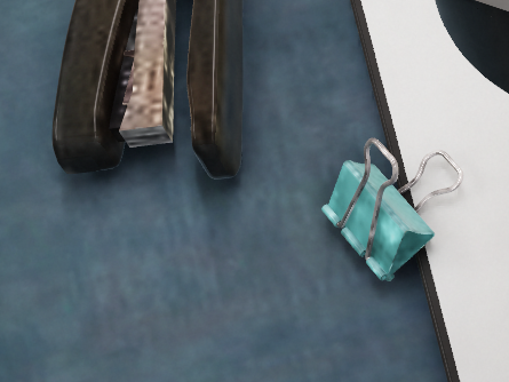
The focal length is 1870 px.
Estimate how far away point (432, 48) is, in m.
0.582
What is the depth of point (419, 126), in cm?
57.0
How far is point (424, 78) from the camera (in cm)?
57.8
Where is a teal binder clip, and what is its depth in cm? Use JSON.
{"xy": [370, 232], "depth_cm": 54.6}
